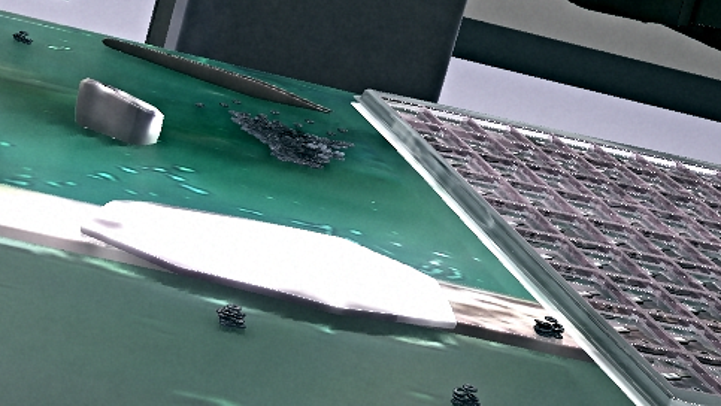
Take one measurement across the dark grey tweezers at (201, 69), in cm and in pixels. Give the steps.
Real size ≈ 13.5 cm
Edges: (106, 38), (329, 113)
Size in the image = √((329 - 106)² + (113 - 38)²) = 235 px
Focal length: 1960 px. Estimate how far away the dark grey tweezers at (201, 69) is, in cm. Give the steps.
Depth = focal length · real size / size in the image = 1960 · 13.5 / 235 = 112.6 cm
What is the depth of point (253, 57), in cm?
126.8
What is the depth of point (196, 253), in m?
0.75
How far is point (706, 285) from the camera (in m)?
0.90
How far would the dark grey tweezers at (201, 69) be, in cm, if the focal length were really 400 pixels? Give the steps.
Depth = focal length · real size / size in the image = 400 · 13.5 / 235 = 23.0 cm
